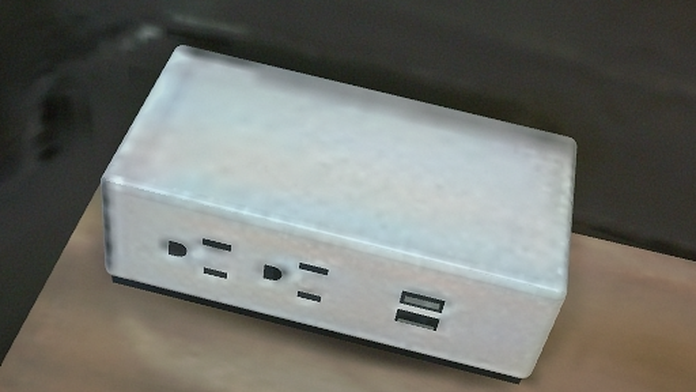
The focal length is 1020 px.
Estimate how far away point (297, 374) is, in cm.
31.5
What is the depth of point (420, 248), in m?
0.292
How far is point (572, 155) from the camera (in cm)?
33.1
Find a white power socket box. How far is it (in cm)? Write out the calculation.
Pixel: (301, 244)
Edge pixels: (115, 153), (567, 266)
Span in pixels = √((567 − 115)² + (266 − 153)²) = 466 px
Real span ≈ 13.7 cm
Distance = focal length × real span ÷ span in pixels = 1020 × 13.7 ÷ 466 = 30.0 cm
